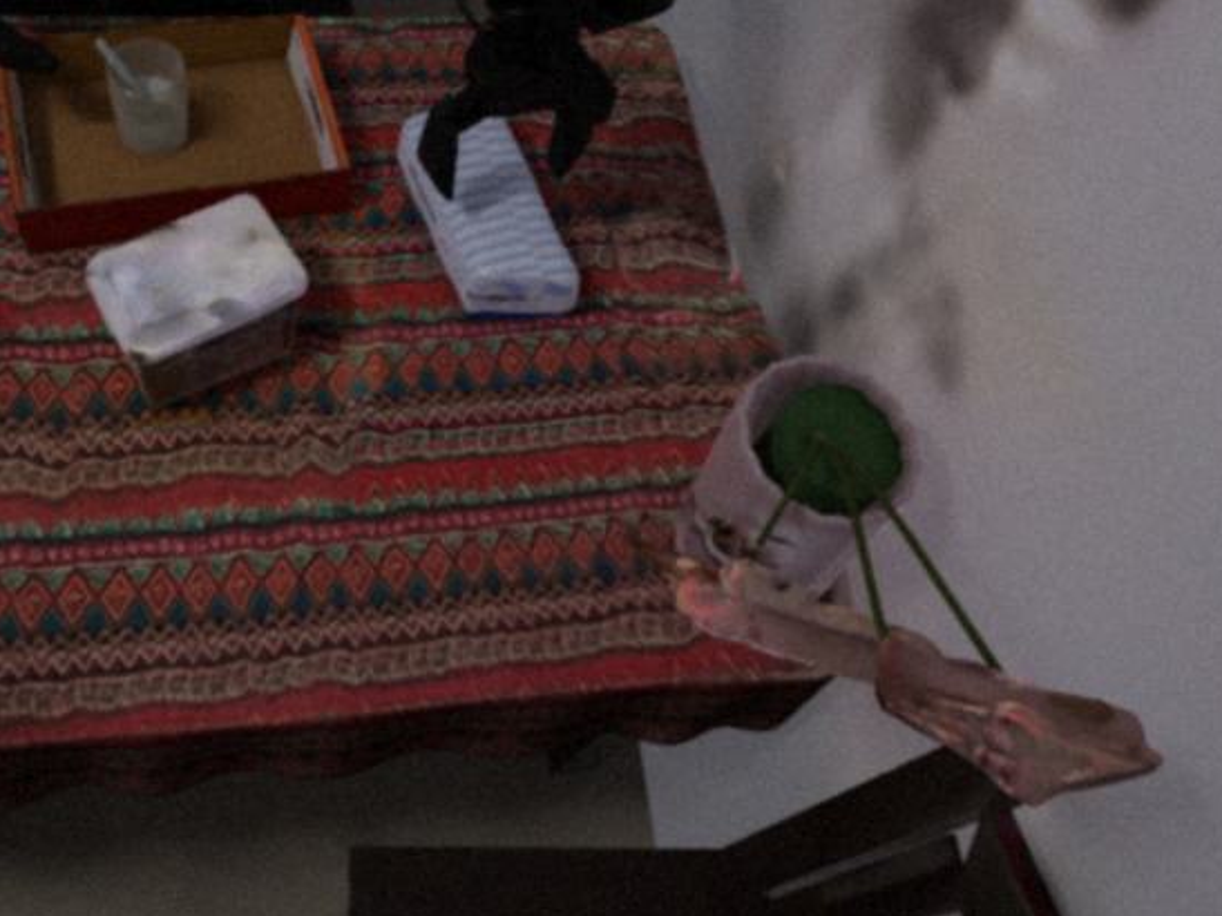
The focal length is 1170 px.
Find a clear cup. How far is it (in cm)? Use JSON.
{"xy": [150, 128], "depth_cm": 117.4}
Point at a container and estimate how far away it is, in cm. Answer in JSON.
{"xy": [251, 336], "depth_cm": 104.8}
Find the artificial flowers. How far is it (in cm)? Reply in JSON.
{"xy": [925, 689], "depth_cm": 61.0}
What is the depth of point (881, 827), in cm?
93.8
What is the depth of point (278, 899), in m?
1.567
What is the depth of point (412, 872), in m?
1.181
